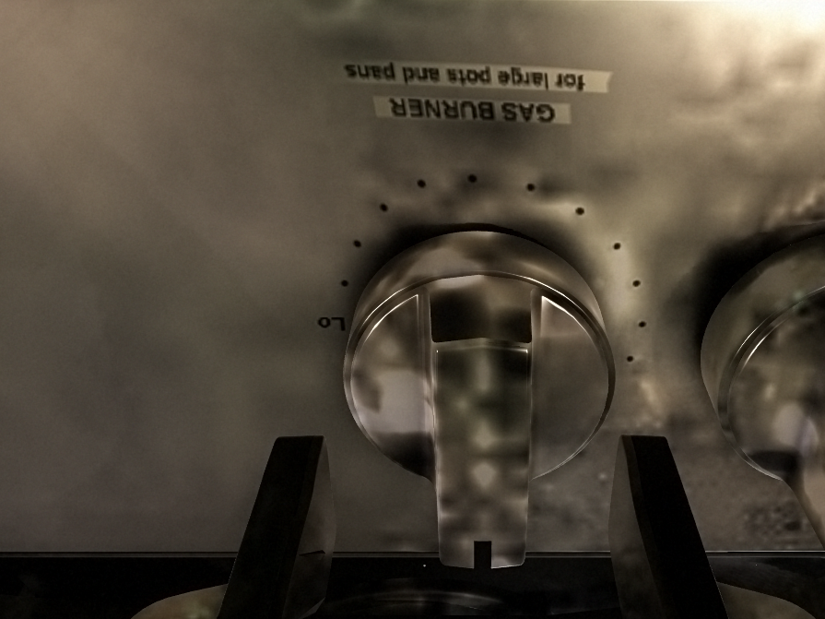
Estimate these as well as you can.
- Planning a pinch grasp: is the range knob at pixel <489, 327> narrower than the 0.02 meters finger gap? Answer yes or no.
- No.
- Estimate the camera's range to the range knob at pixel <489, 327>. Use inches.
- Close to 4.9 inches.
